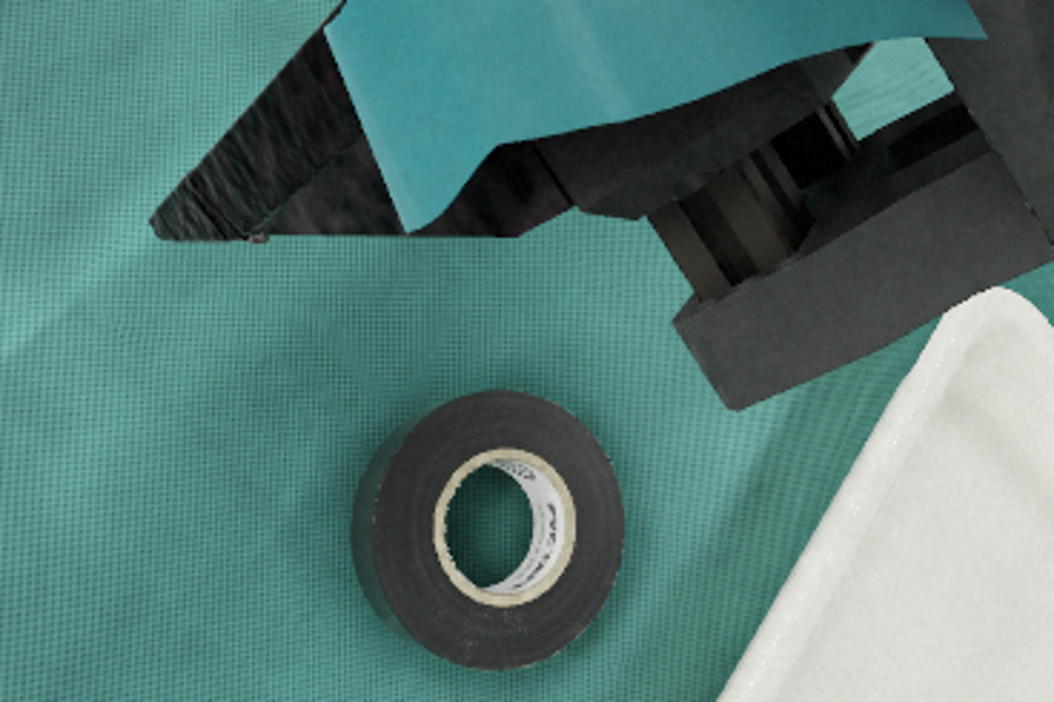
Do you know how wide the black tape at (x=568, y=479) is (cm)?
7
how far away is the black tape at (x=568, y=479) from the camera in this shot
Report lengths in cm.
24
